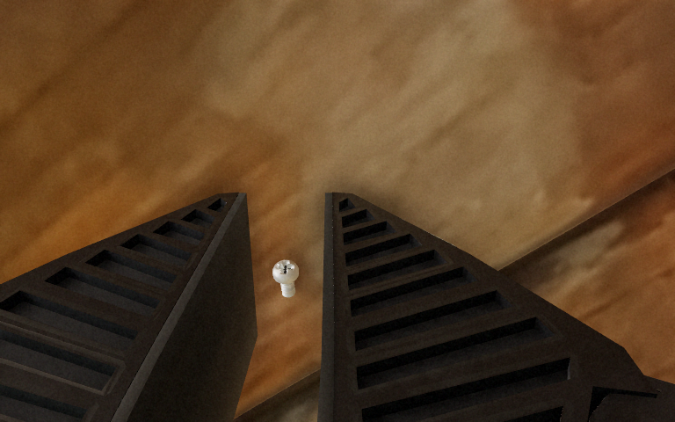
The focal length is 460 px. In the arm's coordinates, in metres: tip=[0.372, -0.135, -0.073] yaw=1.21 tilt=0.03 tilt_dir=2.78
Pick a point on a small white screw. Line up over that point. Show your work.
Small white screw: pixel (288, 275)
Going straight down, the gripper lands at: (296, 235)
Error right in the picture ~ -0.001 m
Error up in the picture ~ -0.006 m
Picture right, in the arm's axes = (cos(yaw), sin(yaw)) = (cos(1.21), sin(1.21)) = (0.353, 0.936)
Picture up, in the arm's axes = (-sin(yaw), cos(yaw)) = (-0.936, 0.353)
Move = error right * picture right + error up * picture up = -0.001 * (0.353, 0.936) + (-0.006) * (-0.936, 0.353) = (0.005, -0.003) m
Goal = tip + move = (0.372, -0.135) + (0.005, -0.003) = (0.377, -0.138) m
Length of the move = sqrt(0.005**2 + (-0.003)**2) = 0.006 m
Lined up before moving (within 0.02 m)? 0.006 < 0.02, so yes
